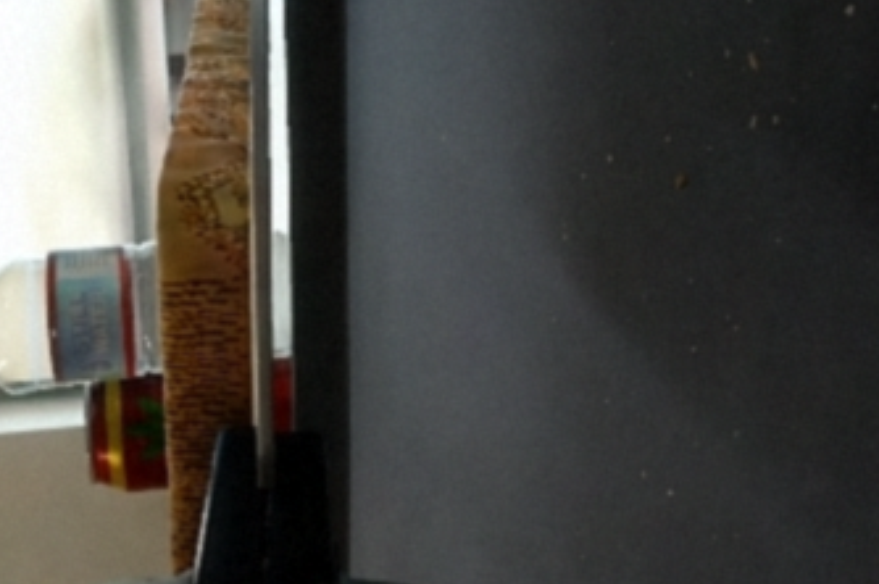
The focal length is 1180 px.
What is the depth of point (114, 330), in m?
0.53
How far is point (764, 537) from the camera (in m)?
0.16
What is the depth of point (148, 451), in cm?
58.0
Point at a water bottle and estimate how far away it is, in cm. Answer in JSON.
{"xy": [114, 338], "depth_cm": 53.1}
